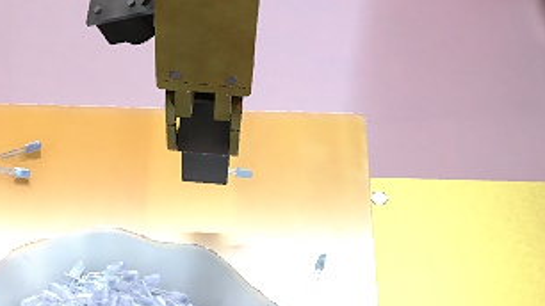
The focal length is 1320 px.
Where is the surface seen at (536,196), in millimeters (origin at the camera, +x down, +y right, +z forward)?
(33, 201, 1002)

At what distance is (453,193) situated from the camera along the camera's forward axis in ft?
3.277

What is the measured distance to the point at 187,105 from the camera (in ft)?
1.853

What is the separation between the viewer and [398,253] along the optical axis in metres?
0.964

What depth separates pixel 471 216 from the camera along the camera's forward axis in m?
0.987

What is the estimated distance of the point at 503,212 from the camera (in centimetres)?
99.1

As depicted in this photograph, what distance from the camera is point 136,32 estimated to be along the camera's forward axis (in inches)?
22.74

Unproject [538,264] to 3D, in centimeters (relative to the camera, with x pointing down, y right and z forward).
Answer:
(8.2, 19.5, 96.6)

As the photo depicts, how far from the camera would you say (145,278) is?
65.9cm

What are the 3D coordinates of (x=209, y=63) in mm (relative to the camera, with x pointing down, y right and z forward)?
(-36, -26, 538)

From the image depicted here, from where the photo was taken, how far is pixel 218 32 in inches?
20.59

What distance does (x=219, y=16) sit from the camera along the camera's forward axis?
51.5 centimetres
